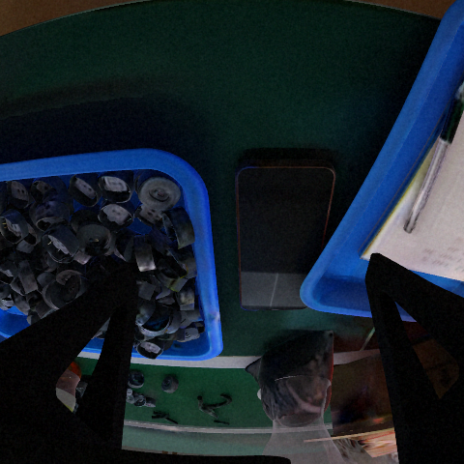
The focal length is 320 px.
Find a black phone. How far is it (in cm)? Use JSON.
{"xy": [303, 190], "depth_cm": 21.8}
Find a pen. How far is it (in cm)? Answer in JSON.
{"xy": [435, 163], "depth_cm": 18.8}
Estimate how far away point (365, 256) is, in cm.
25.9
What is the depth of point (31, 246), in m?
0.252
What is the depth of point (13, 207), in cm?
22.5
